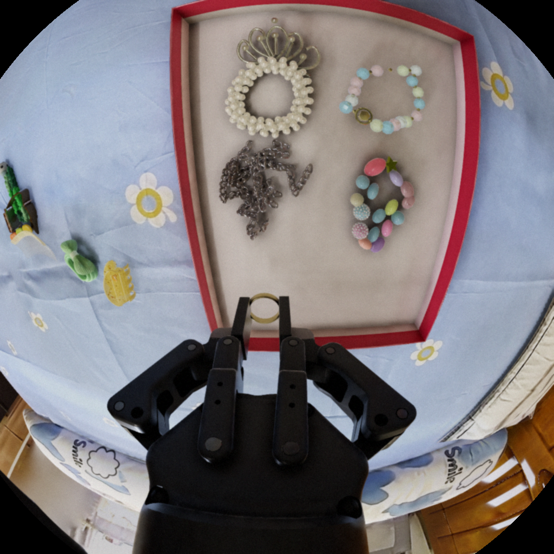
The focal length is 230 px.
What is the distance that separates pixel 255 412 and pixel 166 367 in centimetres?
4.6

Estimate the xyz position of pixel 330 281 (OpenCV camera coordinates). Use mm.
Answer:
(46, 3, 198)

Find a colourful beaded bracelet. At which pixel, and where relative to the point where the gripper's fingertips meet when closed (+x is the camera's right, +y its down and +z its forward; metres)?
[378,163], offset (0.077, -0.099, -0.024)

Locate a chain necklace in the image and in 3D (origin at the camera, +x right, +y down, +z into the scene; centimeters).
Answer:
(258, 187), at (-1.2, -6.1, 15.2)

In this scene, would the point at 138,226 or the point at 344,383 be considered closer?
the point at 344,383

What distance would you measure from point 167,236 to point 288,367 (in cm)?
14.8

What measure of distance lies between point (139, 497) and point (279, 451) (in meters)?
0.853

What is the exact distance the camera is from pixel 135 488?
425 mm

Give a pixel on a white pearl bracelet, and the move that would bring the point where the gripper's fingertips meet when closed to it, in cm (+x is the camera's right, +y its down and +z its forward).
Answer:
(241, 120), offset (-1.4, -12.0, -3.6)

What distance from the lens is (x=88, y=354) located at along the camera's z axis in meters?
0.263

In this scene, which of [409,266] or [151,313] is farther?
[151,313]

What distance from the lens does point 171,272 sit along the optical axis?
20.1cm

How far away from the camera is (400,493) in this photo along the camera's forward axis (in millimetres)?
390

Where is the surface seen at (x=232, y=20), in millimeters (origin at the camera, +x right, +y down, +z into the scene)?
(-31, -179, 91)

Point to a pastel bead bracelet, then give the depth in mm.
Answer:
[376,124], 111 mm

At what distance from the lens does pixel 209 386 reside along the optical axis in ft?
0.279

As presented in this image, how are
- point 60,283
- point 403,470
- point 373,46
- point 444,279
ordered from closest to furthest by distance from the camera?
point 373,46
point 444,279
point 60,283
point 403,470

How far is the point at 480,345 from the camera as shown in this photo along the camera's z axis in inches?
9.72

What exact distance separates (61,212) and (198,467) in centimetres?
26.3

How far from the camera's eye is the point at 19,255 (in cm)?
19.2

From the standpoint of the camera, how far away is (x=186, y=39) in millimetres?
95
